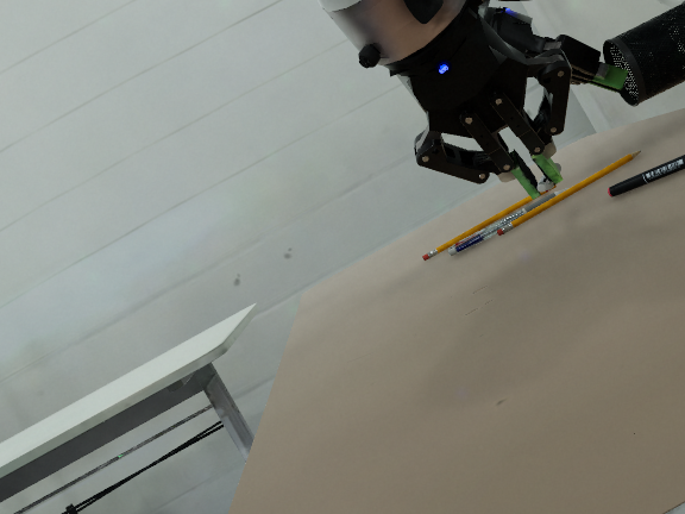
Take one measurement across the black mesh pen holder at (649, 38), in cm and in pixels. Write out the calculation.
Real size ≈ 7.9 cm
Edges: (648, 20), (678, 84)
Size in the image = sqrt((678 - 648)^2 + (84 - 20)^2) = 71 px
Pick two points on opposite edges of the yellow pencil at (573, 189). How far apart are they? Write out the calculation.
Real size ≈ 18.2 cm
Edges: (497, 234), (640, 150)
Size in the image = sqrt((640 - 497)^2 + (234 - 150)^2) = 166 px
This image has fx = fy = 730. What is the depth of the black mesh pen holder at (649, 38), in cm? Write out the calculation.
Depth = focal length * real size / size in the image = 730 * 7.9 / 71 = 81.2 cm
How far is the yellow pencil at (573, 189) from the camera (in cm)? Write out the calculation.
Depth = focal length * real size / size in the image = 730 * 18.2 / 166 = 80.0 cm
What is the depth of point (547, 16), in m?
2.255
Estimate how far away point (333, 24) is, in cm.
234.6
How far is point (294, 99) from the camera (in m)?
2.351
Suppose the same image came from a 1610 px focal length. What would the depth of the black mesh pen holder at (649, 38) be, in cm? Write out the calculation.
Depth = focal length * real size / size in the image = 1610 * 7.9 / 71 = 179.1 cm
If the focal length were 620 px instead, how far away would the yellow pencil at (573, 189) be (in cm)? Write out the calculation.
Depth = focal length * real size / size in the image = 620 * 18.2 / 166 = 68.0 cm
